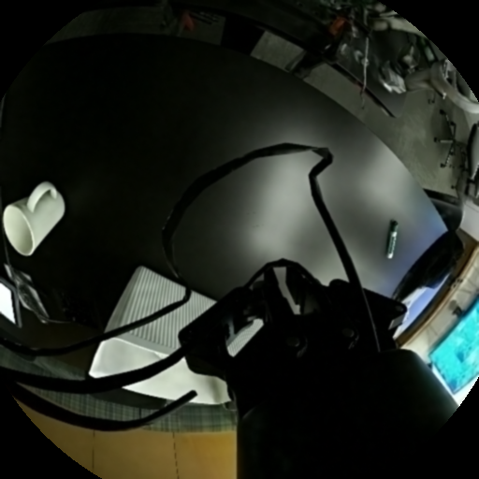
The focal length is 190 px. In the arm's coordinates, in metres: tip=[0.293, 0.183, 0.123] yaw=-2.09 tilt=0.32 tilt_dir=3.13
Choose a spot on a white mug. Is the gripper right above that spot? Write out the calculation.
White mug: pixel (25, 224)
Going straight down, the gripper lands at: (244, 208)
Gap right in the image ≈ -0.381 m
Gap up in the image ≈ 0.064 m (measured in the arm's xy plane; from this camera angle, the point appears below the landing spot)
Image right, in the arm's axes = (cos(yaw), sin(yaw)) = (cos(-2.09), sin(-2.09)) = (-0.496, -0.868)
Image up, in the arm's axes = (-sin(yaw), cos(yaw)) = (0.868, -0.496)
Move = gap right × image right + gap up × image up = -0.381 × (-0.496, -0.868) + 0.064 × (0.868, -0.496) = (0.245, 0.299) m
New position = tip + move = (0.293, 0.183) + (0.245, 0.299) = (0.538, 0.482) m
Distance to move = √(0.245² + 0.299²) = 0.387 m
Lined up (within 0.02 m)? 0.387 ≥ 0.02, so no
